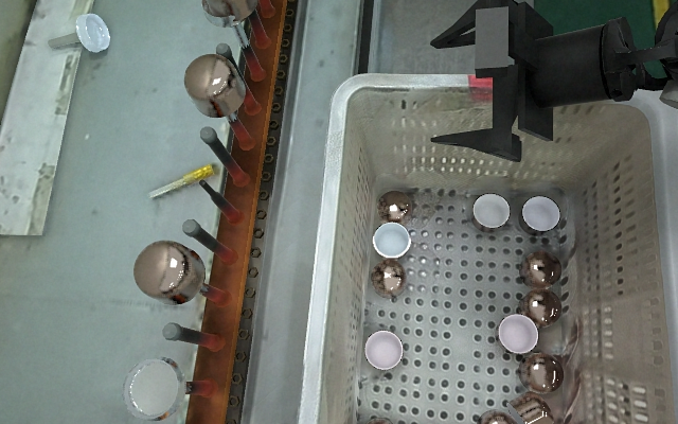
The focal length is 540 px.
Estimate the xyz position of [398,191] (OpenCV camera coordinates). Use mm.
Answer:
(93, -32, 834)

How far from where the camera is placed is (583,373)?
69.0cm

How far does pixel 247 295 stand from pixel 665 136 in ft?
1.61

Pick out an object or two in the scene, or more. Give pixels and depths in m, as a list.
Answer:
- white round holder (92,38): 0.792 m
- shiny copper cap (202,77): 0.520 m

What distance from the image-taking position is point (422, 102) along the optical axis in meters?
0.61

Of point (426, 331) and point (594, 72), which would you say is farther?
point (426, 331)

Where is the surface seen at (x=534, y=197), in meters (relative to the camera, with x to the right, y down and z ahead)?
(0.291, -0.021, 0.803)

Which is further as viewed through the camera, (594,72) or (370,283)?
(370,283)

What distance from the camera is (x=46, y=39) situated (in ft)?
2.70

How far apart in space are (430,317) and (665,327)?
0.35m

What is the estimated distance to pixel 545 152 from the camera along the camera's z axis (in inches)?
27.40

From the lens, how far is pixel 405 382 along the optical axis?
2.563 feet

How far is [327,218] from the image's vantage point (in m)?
0.55

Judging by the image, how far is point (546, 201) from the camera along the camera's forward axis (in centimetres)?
81.0

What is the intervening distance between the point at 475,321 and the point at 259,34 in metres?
0.51

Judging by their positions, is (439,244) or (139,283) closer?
(139,283)

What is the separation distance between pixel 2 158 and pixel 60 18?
9.34 inches

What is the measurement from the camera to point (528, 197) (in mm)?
842
